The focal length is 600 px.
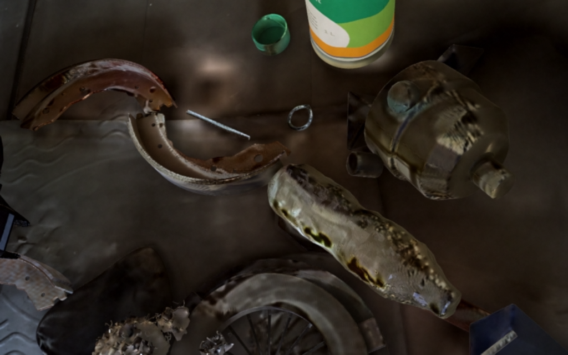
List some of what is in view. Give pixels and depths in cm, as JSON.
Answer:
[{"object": "mottled tan brake shoe", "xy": [24, 268], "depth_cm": 63.7}, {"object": "dark blue container", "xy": [506, 339], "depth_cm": 46.6}, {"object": "curved brake shoe", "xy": [219, 184], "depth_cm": 61.9}, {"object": "reddish-brown brake shoe", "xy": [99, 72], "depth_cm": 70.9}, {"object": "brownish-grey metal machinery", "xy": [422, 101], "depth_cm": 53.5}, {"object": "crumpled plastic bottle", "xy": [369, 257], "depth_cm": 51.8}]

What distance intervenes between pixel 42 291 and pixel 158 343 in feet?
0.50

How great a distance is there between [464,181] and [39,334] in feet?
1.49

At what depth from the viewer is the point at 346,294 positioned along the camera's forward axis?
58.3cm

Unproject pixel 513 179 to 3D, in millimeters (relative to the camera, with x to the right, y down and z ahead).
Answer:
(199, 2, 518)

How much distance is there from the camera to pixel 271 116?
2.221 feet

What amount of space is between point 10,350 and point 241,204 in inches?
11.40

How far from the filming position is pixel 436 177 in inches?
20.88

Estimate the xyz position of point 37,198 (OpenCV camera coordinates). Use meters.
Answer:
(-0.285, 0.025, 0.690)

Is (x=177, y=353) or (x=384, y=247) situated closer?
(x=384, y=247)

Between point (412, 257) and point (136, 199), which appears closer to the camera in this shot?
point (412, 257)

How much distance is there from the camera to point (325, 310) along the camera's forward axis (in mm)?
569

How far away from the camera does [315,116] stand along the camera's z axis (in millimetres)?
671

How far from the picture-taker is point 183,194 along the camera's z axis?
0.67 m

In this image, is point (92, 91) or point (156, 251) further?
point (92, 91)

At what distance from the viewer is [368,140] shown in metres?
0.59

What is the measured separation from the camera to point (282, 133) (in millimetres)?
671

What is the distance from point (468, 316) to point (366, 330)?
0.10 metres
